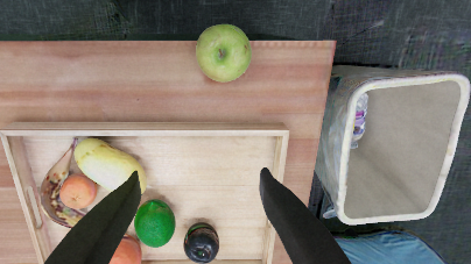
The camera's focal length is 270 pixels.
### Which way is the green lime at pixel (150, 215) from the fingertips, left or right, and how far? A rough figure will do.
Maybe 0.08 m to the left.

### Determine whether the green apple at pixel (233, 51) is positioned to the right of the gripper in the frame.
yes

### how much left or right till im lined up with the small orange tangerine at pixel (74, 187)
A rough figure will do.
0.20 m to the left, approximately.

### relative position of the brown spotted banana at pixel (61, 213) wrt fingertips in gripper coords
A rough figure will do.
Travel 0.23 m to the left, 0.18 m down and 0.19 m forward.

### how far away is the small orange tangerine at pixel (74, 187) from the camera in this shot
A rough figure will do.
I'd say 0.41 m.

### How far forward along the approach axis does the green lime at pixel (150, 215) sit relative to the gripper's fingertips? A rough figure will do.
0.17 m in the pointing direction.

### Robot self-check: advance 0.075 m in gripper direction; still short of the green apple at pixel (233, 51)?
yes

### The black plum at pixel (204, 240): offset from the fingertips, in the hand frame? A rough figure will do.
0.00 m to the right, 0.22 m down and 0.17 m forward from the fingertips.

